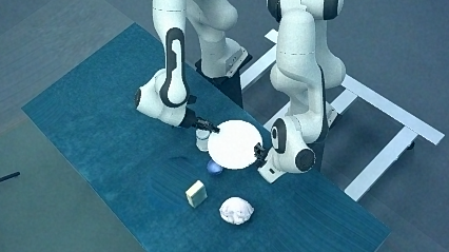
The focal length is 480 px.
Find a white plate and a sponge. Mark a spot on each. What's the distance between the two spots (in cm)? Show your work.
White plate: pixel (240, 134), depth: about 183.2 cm
Sponge: pixel (194, 197), depth: about 177.1 cm
Gap in the image plane: about 29.3 cm
Depth gap = 183.2 - 177.1 = 6.1 cm
Total distance = sqrt(gap in the image plane^2 + depth gap^2) = sqrt(29.3^2 + 6.1^2) = 29.9 cm
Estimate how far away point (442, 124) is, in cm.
272.6
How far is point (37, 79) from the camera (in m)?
3.27
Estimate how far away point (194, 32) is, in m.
3.32
